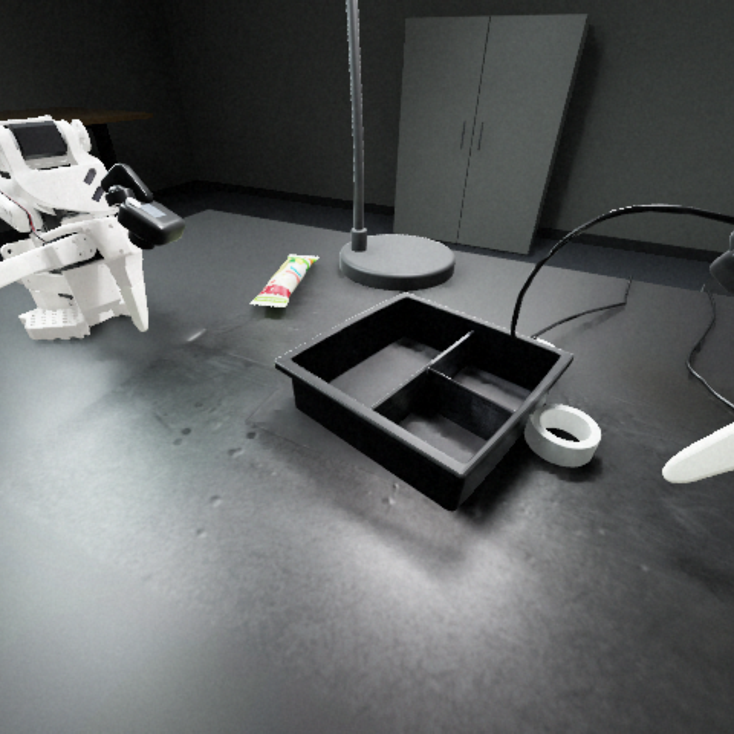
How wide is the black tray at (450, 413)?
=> Around 17 cm, I'd say.
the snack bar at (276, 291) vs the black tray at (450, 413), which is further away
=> Looks like the snack bar.
